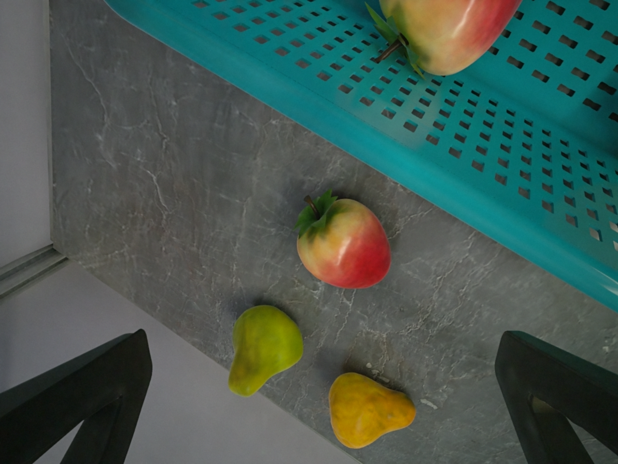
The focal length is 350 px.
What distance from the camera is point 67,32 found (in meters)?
0.293

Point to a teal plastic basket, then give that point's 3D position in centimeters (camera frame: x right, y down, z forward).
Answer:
(512, 231), at (7.6, 0.0, 12.9)

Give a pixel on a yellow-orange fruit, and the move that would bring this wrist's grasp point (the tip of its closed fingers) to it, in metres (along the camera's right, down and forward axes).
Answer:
[390, 411], offset (0.073, 0.135, 0.236)

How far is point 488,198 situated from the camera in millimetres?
129

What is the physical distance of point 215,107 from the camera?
276mm

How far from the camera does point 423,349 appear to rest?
0.315 meters

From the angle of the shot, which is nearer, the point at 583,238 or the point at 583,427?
the point at 583,427

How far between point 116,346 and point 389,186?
0.697 feet

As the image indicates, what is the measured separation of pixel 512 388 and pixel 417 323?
0.229 meters

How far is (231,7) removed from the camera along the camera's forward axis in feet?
0.521

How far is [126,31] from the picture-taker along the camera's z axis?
0.272 m

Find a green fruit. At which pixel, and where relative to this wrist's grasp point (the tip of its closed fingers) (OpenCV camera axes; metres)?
[271,350], offset (-0.039, 0.078, 0.234)

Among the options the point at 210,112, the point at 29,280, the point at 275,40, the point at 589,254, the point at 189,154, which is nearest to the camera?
the point at 589,254

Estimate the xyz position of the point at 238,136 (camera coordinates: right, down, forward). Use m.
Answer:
(-0.057, -0.078, 0.280)

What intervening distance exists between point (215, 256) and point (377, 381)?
0.212 metres

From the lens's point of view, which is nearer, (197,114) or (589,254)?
(589,254)

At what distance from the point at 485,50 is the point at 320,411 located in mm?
406

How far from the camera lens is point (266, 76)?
0.446 ft

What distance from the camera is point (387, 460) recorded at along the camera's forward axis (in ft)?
1.377

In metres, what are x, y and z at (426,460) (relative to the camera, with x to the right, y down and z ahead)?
(0.133, 0.258, 0.393)
